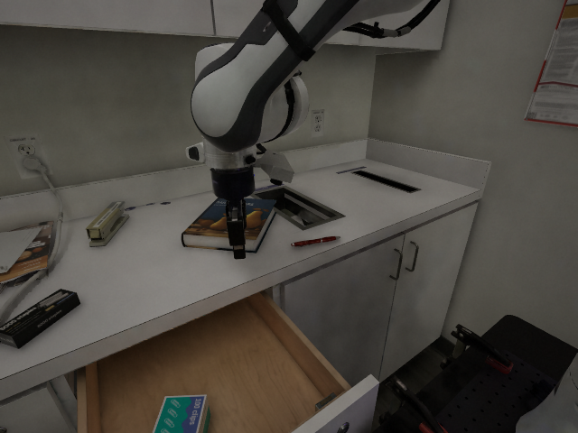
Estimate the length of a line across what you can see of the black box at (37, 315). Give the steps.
Physical size ~ 4.9 cm
Edges: (31, 306), (46, 329)
Size in pixels = sqrt((46 - 31)**2 + (329 - 306)**2) = 27 px
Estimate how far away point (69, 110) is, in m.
0.827
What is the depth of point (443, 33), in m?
1.101
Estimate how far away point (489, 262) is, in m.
1.164
